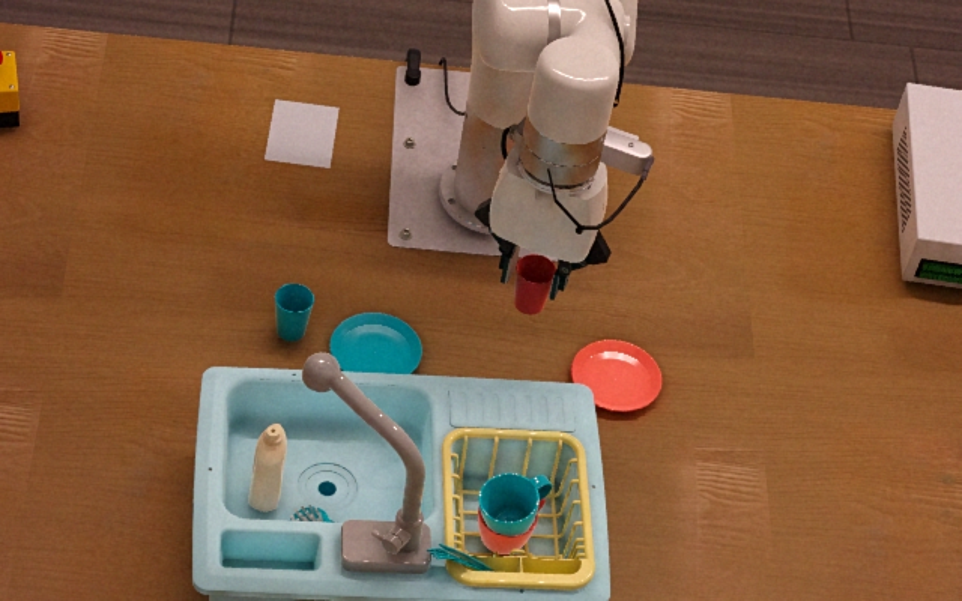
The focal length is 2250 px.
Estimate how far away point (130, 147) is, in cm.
258.3
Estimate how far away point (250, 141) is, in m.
2.61
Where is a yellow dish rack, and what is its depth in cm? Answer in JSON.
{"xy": [552, 570], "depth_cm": 215.1}
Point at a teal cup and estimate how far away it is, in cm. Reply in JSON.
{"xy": [286, 314], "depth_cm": 238.2}
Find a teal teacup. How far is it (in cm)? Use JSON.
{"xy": [514, 514], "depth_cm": 220.8}
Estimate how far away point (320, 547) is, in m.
2.12
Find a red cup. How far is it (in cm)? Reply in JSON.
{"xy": [528, 281], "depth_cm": 228.1}
